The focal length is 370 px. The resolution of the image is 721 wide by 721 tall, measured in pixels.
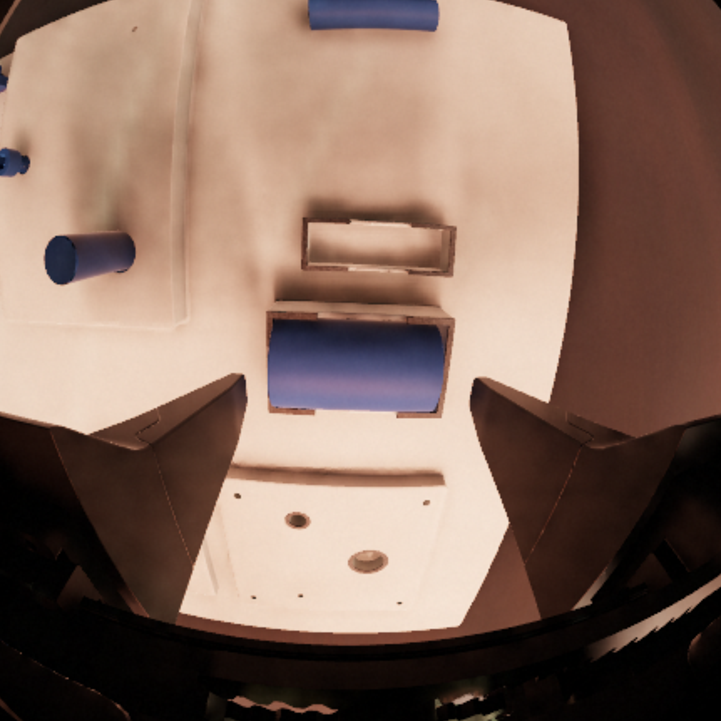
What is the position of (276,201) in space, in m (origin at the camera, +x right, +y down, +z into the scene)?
(-0.031, -0.060, 0.128)

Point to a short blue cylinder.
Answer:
(62, 255)

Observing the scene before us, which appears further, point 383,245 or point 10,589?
point 383,245

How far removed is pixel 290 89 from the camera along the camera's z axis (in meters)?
0.112

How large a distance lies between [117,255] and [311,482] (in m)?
0.126

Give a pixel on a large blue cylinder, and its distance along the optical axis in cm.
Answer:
[415, 373], 11.9 cm

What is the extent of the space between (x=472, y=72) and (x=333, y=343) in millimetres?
123

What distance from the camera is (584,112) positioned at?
12.4 cm

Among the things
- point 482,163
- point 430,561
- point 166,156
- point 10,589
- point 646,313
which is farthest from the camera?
point 430,561

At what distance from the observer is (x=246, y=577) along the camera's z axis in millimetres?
187

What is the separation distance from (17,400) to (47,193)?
0.129 meters

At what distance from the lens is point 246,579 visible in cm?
18.7

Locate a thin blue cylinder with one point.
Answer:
(327, 10)

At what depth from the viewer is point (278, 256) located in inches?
5.33

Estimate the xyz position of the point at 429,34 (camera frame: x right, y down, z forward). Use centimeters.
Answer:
(3.1, -12.9, 10.6)

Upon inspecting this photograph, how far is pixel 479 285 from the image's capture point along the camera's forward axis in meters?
0.144

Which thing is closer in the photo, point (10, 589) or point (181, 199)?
point (10, 589)

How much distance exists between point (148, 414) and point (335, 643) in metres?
0.283

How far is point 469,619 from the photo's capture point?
9.48 inches

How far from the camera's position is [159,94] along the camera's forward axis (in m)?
0.097
